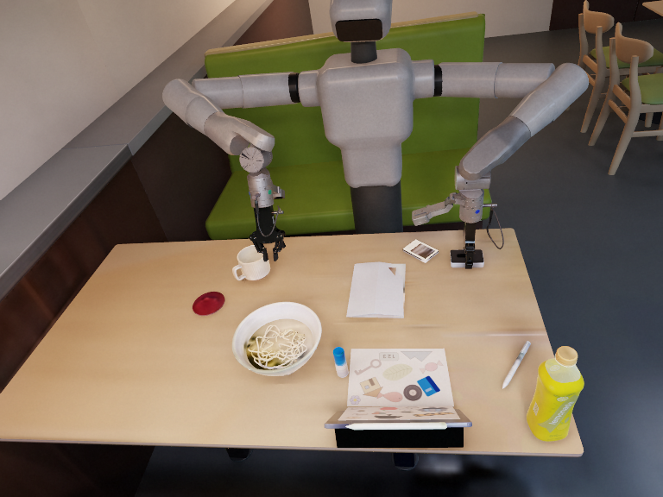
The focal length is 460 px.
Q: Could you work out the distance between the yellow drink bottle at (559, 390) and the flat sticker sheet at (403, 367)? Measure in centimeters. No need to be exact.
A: 35 centimeters
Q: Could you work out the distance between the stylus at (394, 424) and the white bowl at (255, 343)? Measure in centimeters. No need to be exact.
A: 42 centimeters
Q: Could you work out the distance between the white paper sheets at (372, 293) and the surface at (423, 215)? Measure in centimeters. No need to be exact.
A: 25 centimeters
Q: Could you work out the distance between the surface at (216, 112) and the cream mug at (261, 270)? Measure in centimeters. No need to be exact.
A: 45 centimeters
